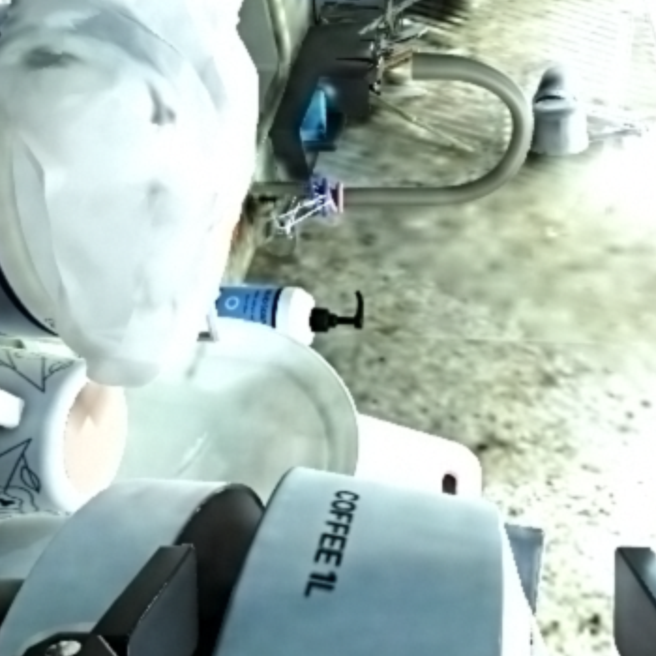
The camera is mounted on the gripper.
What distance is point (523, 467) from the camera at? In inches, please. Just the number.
26.7
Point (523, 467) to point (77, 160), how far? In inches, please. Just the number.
23.2
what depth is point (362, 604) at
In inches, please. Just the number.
6.6
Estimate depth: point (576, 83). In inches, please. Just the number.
38.8
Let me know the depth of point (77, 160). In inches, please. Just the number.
6.6
